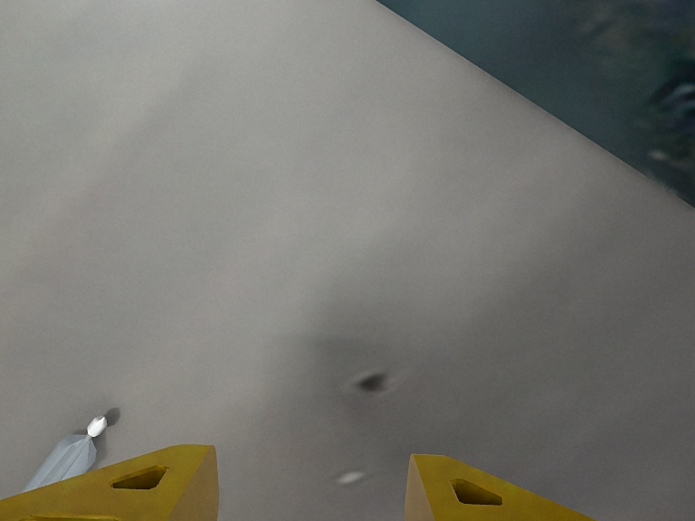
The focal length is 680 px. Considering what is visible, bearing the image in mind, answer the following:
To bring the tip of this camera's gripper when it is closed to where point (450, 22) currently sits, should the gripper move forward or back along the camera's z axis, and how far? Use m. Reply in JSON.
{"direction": "forward", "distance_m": 0.023}

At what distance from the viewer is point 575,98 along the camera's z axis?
4.78 inches

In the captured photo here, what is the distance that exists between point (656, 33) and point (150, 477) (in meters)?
0.11

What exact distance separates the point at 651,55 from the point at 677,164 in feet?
0.07

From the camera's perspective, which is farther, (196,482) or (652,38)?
(652,38)

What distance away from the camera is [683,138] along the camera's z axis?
0.12 metres

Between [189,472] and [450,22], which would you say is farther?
[450,22]

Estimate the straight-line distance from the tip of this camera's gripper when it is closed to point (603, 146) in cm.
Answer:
8.0

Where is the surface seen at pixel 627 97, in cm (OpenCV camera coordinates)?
(5.0, -2.9, 12.1)

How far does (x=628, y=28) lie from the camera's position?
0.12 meters

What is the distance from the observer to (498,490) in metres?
0.08

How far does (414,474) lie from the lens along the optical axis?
0.09 metres

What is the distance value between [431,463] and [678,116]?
7.9cm

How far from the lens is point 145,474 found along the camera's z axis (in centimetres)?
8.2

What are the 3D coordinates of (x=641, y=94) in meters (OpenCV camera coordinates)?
(0.052, -0.029, 0.120)

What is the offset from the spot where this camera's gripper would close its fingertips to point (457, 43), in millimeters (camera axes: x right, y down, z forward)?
(25, -68, 25)

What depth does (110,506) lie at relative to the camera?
0.240 ft

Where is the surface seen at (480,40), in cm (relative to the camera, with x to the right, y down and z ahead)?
(2.3, -3.8, 11.8)

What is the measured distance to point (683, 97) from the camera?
120 mm

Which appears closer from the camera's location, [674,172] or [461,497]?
[461,497]

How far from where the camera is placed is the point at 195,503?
8.3 cm

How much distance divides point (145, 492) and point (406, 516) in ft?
0.12

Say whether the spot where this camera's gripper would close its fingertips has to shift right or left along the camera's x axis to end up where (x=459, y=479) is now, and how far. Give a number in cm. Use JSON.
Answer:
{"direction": "right", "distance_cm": 1.9}
